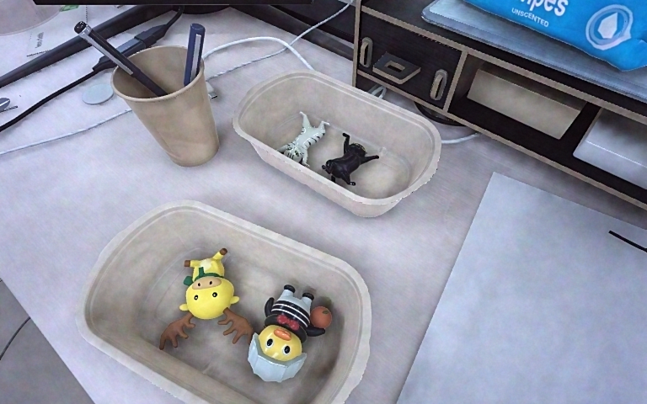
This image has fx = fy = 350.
the depth at the yellow toy moose at (211, 299)?
=> From the lens, the yellow toy moose at (211, 299) is about 0.243 m away.
Pick the nearer of the pale disc at (98, 92) and pixel (564, 384).
=> The pale disc at (98, 92) and pixel (564, 384) differ in depth, and the closer of them is pixel (564, 384).
Which has more distance from the camera: pixel (336, 69) or pixel (142, 173)?
=> Between pixel (142, 173) and pixel (336, 69), the greater distance from the camera belongs to pixel (336, 69).
Tell me the distance from the viewpoint to pixel (64, 152).
=> Relative to the camera, pixel (64, 152) sits at a depth of 0.365 m.
Okay, pixel (258, 202) versus pixel (497, 321): which one's closer to the camera?
=> Of pixel (258, 202) and pixel (497, 321), the shallower in depth is pixel (497, 321).
Less than 0.8 m between the lens and pixel (233, 153)?
=> yes
Distance from the pale disc at (98, 92) to the yellow toy moose at (211, 299)?
=> The Euclidean distance from the yellow toy moose at (211, 299) to the pale disc at (98, 92) measures 0.326 m.
